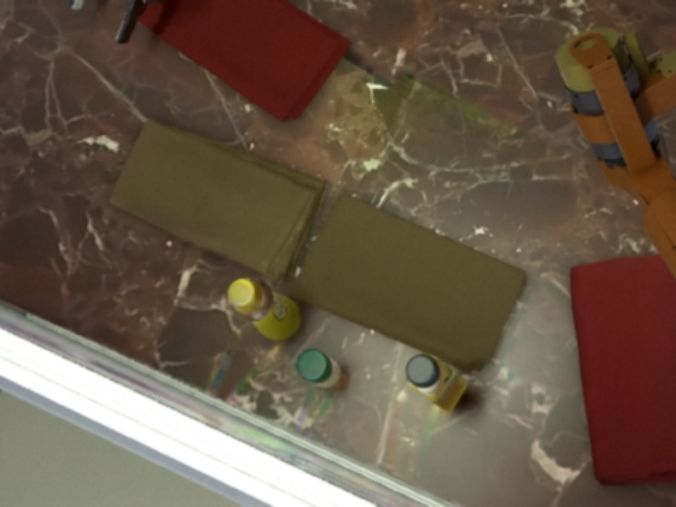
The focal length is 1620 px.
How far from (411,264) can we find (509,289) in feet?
0.392

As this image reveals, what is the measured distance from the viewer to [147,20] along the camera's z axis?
6.700ft

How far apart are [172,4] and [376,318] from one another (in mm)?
483

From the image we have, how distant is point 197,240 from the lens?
77.61 inches

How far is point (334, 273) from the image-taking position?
1936 mm

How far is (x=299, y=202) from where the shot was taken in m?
1.953

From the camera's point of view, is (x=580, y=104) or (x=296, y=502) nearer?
(x=296, y=502)

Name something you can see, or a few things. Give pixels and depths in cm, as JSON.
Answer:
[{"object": "olive green folded napkin", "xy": [448, 307], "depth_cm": 190.3}, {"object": "red folded napkin", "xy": [624, 373], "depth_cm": 184.9}, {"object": "yellow capped sauce bottle", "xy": [282, 311], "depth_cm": 186.1}]

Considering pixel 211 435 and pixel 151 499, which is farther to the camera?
pixel 151 499

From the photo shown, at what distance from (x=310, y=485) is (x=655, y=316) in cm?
85.8

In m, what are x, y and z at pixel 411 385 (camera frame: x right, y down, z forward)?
(0.080, 0.142, 1.750)

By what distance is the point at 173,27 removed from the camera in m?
2.033

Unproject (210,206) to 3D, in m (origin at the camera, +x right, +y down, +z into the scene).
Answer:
(-0.155, -0.057, 1.975)

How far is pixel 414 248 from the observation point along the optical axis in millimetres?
1922

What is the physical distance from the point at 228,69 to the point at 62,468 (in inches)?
39.39

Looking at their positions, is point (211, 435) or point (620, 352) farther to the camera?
point (620, 352)

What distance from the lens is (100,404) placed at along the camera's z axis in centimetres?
112.9

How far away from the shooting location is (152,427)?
44.23 inches
